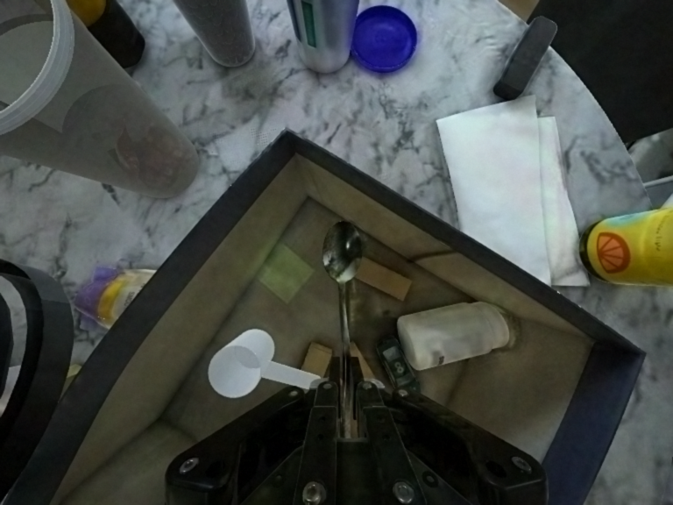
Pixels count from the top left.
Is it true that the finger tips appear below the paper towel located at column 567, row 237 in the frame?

Yes

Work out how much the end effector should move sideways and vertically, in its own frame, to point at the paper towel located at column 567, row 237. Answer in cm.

28.4cm to the right, 11.8cm up

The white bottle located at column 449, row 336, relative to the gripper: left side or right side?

Right

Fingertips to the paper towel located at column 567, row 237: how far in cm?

Roughly 31.9cm

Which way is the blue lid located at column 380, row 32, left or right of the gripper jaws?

Right

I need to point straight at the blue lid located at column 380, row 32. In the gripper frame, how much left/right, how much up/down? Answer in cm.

5.1cm to the right, 38.5cm up

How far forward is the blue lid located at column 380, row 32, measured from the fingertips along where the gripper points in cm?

Roughly 7.6cm

